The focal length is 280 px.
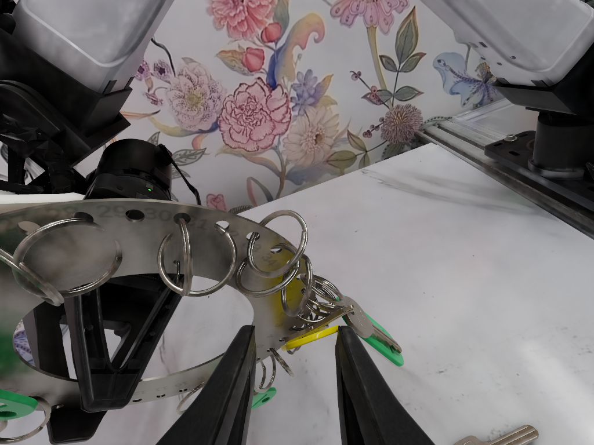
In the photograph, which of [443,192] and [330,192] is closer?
[443,192]

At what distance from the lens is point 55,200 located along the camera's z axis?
0.481 ft

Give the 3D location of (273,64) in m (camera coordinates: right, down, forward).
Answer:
(-0.044, -0.295, 0.517)

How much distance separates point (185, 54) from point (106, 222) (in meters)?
0.551

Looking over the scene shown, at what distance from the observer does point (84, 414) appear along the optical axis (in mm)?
127

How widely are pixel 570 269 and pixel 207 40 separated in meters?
0.595

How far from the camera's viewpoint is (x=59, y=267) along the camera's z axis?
7.1cm

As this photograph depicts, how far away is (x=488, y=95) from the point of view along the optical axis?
0.576 m

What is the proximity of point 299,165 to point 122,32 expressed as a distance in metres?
0.467

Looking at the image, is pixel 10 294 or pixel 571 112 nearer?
pixel 10 294

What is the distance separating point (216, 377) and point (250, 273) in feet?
0.109

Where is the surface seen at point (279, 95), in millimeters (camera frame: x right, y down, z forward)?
(-34, -250, 546)

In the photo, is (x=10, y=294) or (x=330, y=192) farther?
(x=330, y=192)

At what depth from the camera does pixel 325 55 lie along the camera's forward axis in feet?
1.692

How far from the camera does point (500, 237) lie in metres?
0.304

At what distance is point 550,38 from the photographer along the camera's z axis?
21.8cm

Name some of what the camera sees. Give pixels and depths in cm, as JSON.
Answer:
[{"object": "steel keyring hoop", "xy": [74, 245], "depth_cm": 6.8}, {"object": "yellow key tag", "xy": [298, 336], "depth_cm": 12.5}]

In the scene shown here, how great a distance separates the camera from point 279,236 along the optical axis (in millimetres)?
87
